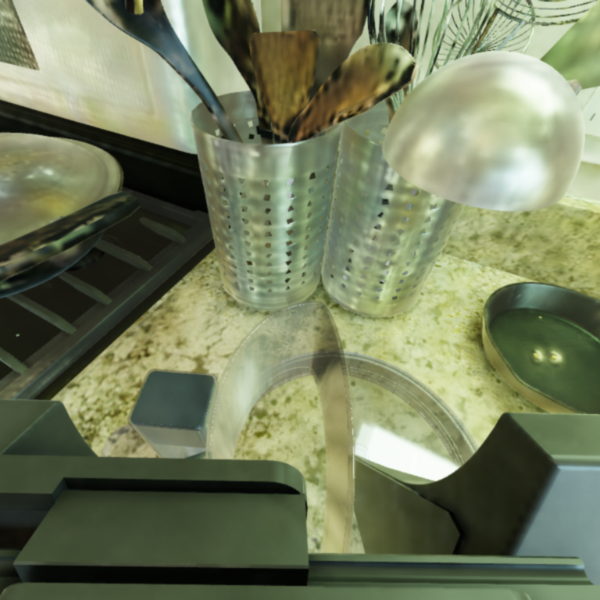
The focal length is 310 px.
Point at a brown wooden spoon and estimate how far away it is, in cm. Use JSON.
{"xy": [394, 73], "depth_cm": 17.2}
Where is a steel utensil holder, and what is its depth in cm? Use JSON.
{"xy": [290, 158], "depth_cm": 21.9}
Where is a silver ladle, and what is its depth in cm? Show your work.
Position in the image: (455, 126)
Endpoints: (466, 204), (512, 51)
Size in pixels = sqrt((512 - 466)^2 + (204 - 51)^2) = 160 px
Actual size ≈ 6.1 cm
Distance = focal length * actual size / size in pixels = 310 * 6.1 / 160 = 11.8 cm
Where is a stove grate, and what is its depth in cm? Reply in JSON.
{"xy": [47, 369], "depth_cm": 27.0}
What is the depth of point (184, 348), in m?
0.313
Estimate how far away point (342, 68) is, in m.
0.192
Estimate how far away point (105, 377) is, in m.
0.290
